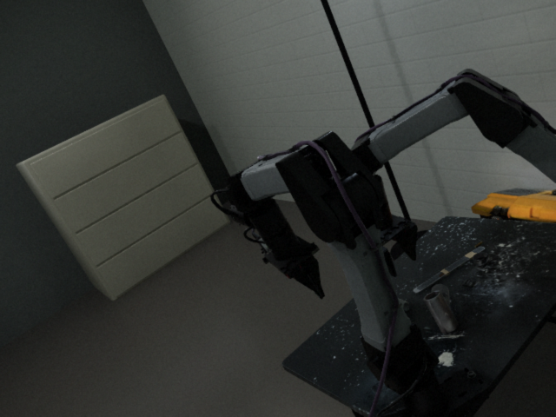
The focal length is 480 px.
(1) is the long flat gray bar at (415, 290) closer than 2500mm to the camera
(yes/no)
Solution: yes
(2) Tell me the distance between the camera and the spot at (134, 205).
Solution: 2557mm
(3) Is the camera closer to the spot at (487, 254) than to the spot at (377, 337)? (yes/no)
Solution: no
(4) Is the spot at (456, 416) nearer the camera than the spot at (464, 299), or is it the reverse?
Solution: the spot at (456, 416)
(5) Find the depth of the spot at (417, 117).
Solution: 833mm
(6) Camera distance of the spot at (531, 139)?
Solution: 770mm
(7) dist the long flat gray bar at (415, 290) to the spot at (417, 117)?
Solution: 417mm
